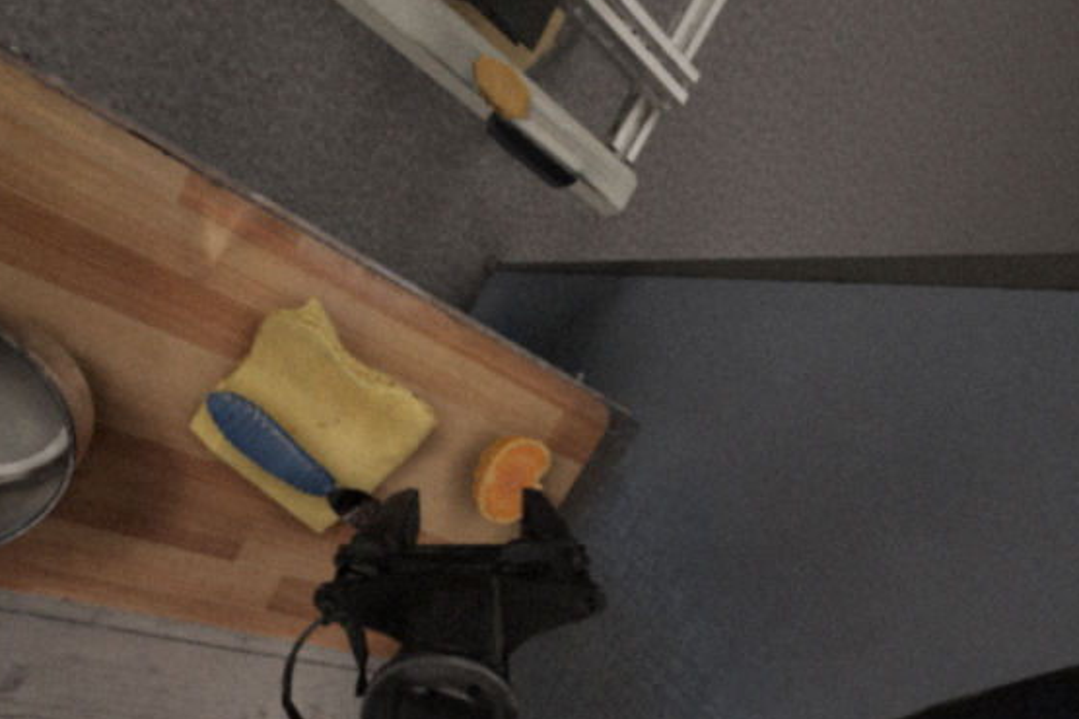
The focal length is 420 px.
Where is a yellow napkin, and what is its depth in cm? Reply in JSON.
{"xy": [347, 399], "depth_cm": 23.2}
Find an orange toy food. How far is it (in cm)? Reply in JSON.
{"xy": [520, 467], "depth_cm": 27.0}
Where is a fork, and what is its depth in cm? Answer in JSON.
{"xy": [263, 430], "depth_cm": 22.2}
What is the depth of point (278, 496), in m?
0.253
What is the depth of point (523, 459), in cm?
26.9
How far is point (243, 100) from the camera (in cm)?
66.6
